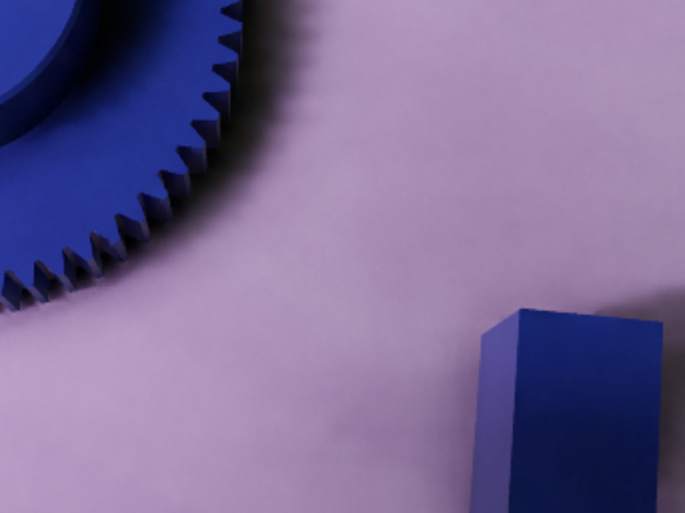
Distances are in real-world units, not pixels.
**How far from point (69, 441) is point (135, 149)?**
The distance is about 3.1 cm.

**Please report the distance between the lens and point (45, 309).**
About 12.7 cm.

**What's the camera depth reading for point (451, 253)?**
The camera is 13.2 cm from point (451, 253).

